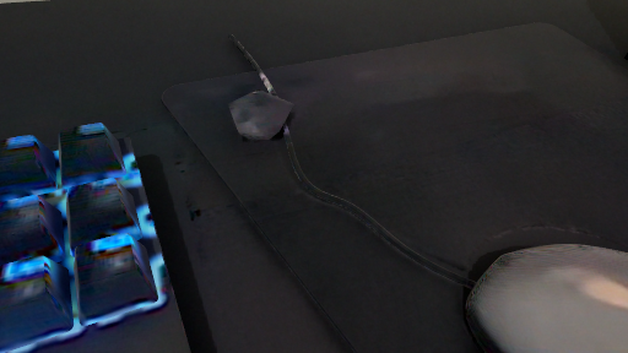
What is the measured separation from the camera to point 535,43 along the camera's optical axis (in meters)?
0.285

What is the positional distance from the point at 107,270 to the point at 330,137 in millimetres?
115

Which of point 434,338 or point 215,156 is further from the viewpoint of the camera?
point 215,156

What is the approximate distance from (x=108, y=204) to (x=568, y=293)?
122mm

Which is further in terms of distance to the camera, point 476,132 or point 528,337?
point 476,132

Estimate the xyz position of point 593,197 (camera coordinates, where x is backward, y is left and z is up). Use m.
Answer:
(-0.176, -0.118, -0.009)

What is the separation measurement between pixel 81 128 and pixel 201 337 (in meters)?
0.073

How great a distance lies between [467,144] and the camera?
196mm

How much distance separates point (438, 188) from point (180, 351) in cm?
11.6

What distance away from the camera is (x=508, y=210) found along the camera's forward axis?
0.166 m

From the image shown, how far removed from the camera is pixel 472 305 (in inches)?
4.90

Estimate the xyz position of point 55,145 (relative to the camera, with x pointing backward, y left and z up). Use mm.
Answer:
(-173, 108, 13)

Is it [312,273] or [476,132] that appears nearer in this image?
[312,273]

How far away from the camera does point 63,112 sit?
0.621 feet

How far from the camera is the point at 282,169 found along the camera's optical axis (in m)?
0.171

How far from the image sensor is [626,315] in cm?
10.0

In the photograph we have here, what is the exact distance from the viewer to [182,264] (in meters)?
0.138

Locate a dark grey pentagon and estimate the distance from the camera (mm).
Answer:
(266, 118), 176 mm
